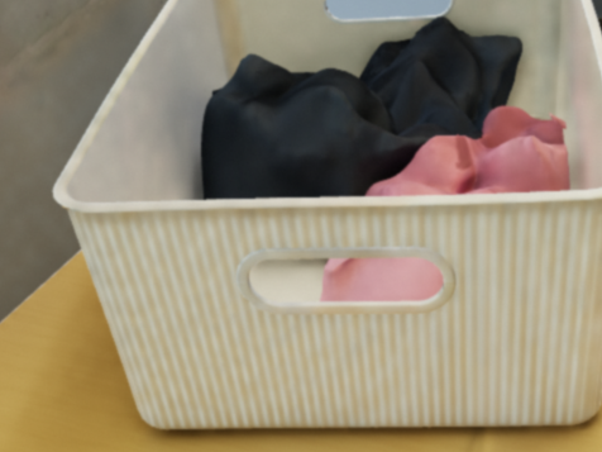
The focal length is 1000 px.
Is the white plastic bin @ (209,342) less than 20 centimetres out from the lens?
Answer: no
Identify whichever of the spot at (86,370) and the spot at (591,374) lies farther from the camera.
Answer: the spot at (86,370)
The white plastic bin @ (209,342) from the spot at (358,423), distance? A rough figure will do.
Answer: 10 centimetres
Measure the spot at (591,374) to the spot at (205,252), straight line. A rough figure will do.
Answer: 21 centimetres
From the camera's point of view, which is nearer: the spot at (146,404) or the spot at (104,20)?
Answer: the spot at (146,404)
Estimate the camera's range to the spot at (267,327). A rough figure will do.
Answer: 53 centimetres
does the spot at (358,423) exceed 140 centimetres in distance from the camera
Answer: no
